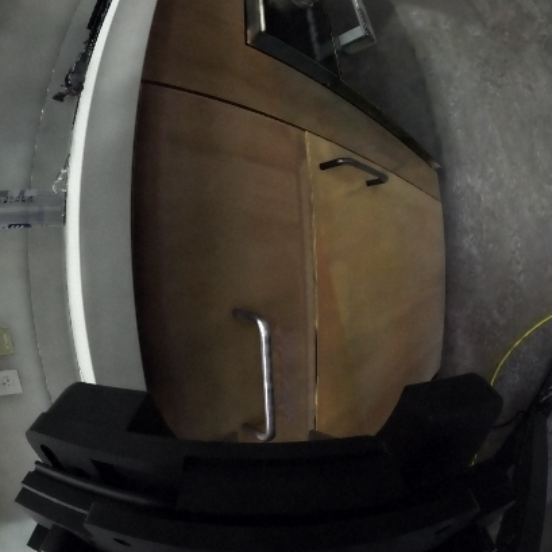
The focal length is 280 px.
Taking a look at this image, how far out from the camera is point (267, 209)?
235 millimetres

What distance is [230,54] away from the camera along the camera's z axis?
0.664ft

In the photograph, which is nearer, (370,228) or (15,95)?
(370,228)

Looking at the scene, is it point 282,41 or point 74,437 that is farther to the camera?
point 282,41

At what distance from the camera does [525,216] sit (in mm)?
544

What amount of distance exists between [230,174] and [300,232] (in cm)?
8.8

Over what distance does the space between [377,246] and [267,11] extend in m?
0.319

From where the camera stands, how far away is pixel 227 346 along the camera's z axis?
20.9 cm

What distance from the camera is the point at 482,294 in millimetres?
660

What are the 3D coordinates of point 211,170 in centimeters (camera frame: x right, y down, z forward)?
(-4.8, -7.8, 19.6)

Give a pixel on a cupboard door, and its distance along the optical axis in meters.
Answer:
[367, 367], 0.362 meters

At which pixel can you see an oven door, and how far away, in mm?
(385, 49), 412 mm

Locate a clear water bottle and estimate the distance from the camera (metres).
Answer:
[11, 211], 0.352 metres

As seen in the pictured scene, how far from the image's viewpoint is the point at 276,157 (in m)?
0.241

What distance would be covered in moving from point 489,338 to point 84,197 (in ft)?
2.999

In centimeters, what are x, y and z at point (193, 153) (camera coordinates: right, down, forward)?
(-5.9, -8.9, 18.5)

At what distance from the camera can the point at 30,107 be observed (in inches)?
18.05

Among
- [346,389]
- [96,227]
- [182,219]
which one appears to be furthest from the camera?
[346,389]

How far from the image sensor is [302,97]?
0.269 metres

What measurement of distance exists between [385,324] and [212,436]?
11.55 inches
